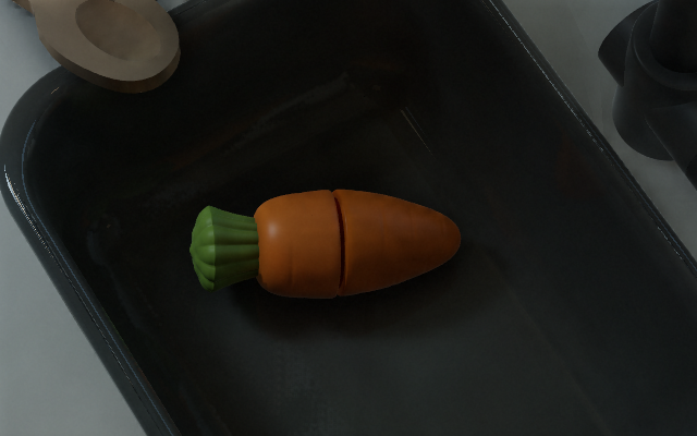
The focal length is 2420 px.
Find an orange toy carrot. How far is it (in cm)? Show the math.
Position in the image: (407, 233)
Endpoints: (395, 197), (399, 283)
Apparent span = √((399 − 395)² + (283 − 197)²) = 86 px
True span ≈ 2.9 cm
Depth = focal length × true span / apparent span = 2420 × 2.9 / 86 = 81.6 cm
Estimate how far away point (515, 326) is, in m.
0.838
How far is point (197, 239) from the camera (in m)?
0.816
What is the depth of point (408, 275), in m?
0.828
